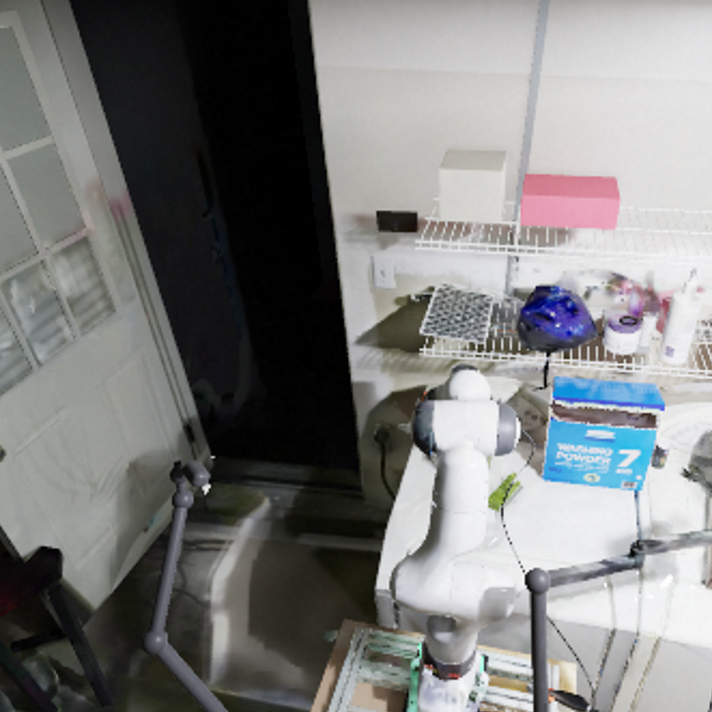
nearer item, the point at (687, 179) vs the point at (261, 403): The point at (687, 179)
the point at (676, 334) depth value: 5.3 ft
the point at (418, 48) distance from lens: 5.5 ft
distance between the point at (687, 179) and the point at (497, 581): 4.1 ft
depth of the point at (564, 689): 4.5 ft
